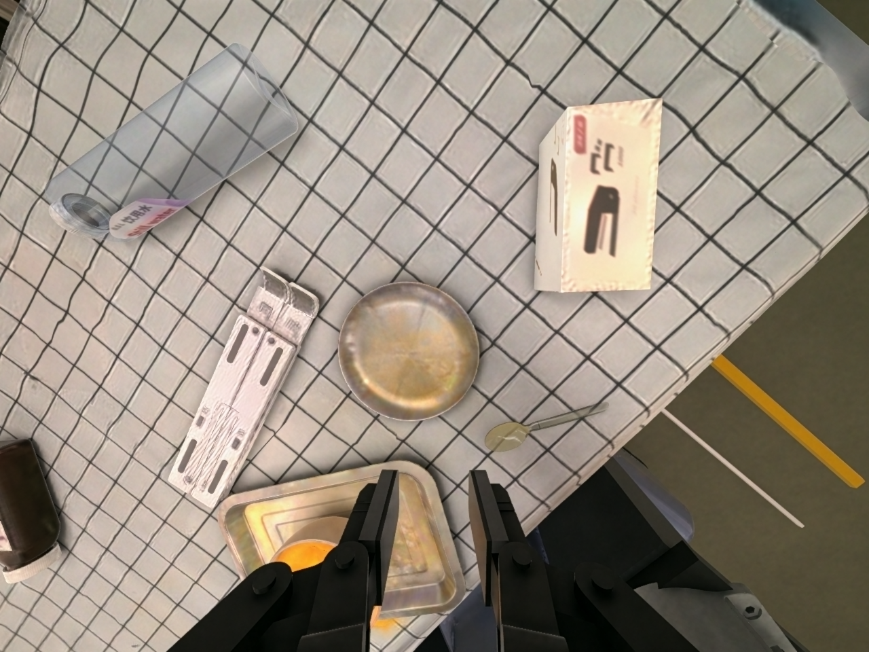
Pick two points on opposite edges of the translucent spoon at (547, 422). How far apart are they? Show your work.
True span ≈ 12.6 cm
Endpoints: (484, 444), (608, 402)
Apparent span = sqrt((608 - 484)^2 + (444 - 402)^2) = 131 px
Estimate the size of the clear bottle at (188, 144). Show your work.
True span ≈ 21.2 cm
Endpoints: (74, 230), (274, 80)
Apparent span = sqrt((274 - 74)^2 + (230 - 80)^2) = 250 px
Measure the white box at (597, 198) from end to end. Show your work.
True span ≈ 12.5 cm
Endpoints: (594, 291), (601, 103)
Apparent span = sqrt((601 - 594)^2 + (291 - 103)^2) = 188 px
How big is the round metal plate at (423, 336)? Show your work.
True span ≈ 14.0 cm
Endpoints: (338, 351), (479, 351)
Apparent span = 479 - 338 = 141 px
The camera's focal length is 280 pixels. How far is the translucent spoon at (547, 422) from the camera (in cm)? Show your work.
Distance from the camera = focal length * true span / apparent span = 280 * 12.6 / 131 = 26.9 cm
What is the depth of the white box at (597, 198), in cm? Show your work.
Distance from the camera = focal length * true span / apparent span = 280 * 12.5 / 188 = 18.6 cm
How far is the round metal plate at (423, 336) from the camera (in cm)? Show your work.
Distance from the camera = focal length * true span / apparent span = 280 * 14.0 / 141 = 27.8 cm
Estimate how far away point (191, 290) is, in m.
0.30
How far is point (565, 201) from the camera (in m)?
0.20
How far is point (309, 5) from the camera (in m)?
0.24
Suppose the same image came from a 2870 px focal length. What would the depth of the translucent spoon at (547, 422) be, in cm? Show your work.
Distance from the camera = focal length * true span / apparent span = 2870 * 12.6 / 131 = 276.0 cm
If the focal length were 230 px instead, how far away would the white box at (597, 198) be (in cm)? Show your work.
Distance from the camera = focal length * true span / apparent span = 230 * 12.5 / 188 = 15.3 cm
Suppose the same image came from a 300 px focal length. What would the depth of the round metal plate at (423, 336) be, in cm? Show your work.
Distance from the camera = focal length * true span / apparent span = 300 * 14.0 / 141 = 29.8 cm
